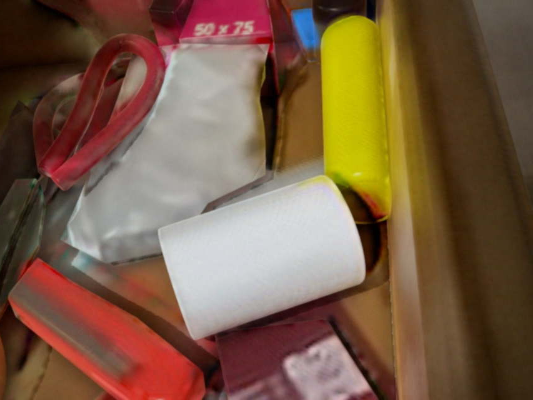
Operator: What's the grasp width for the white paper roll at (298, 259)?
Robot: Approx. 3.7cm.
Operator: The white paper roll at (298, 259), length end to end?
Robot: Approx. 5.8cm.
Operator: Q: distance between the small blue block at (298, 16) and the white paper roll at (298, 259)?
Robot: Approx. 17.0cm.
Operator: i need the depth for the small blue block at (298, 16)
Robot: Approx. 30.1cm.
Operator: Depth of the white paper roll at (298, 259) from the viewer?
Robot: Approx. 17.6cm.
